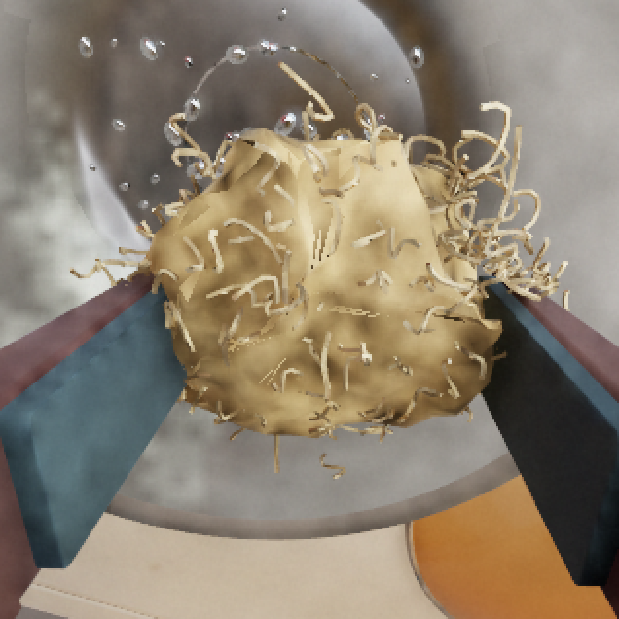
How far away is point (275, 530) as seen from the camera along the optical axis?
15.8cm

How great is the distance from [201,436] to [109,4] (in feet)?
0.436

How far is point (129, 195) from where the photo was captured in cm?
18.6

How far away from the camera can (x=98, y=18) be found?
0.160 meters

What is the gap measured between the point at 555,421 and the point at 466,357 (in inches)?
0.83

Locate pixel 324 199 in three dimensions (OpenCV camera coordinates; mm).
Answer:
(3, -15, 75)

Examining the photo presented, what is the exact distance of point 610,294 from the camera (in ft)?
0.416

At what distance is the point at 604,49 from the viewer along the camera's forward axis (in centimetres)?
11.9

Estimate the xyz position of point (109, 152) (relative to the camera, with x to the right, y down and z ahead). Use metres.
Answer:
(-0.064, -0.050, 0.180)

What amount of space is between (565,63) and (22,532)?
0.490 feet

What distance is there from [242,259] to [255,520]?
109 mm

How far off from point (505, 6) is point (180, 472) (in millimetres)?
165

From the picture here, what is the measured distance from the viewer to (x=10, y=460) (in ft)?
0.164

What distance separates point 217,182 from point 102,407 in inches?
1.45

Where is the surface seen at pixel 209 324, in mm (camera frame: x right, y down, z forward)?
(-16, 3, 84)

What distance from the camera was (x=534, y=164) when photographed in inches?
5.96

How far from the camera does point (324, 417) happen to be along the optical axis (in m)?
0.091

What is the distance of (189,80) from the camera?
0.549ft
